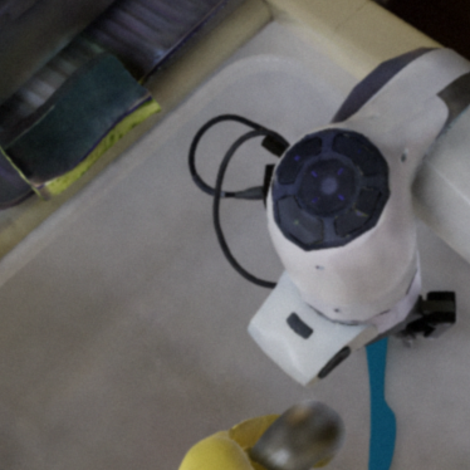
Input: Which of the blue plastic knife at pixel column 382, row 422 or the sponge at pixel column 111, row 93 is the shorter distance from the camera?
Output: It's the sponge.
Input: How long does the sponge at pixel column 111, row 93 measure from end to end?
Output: 11.3 cm.
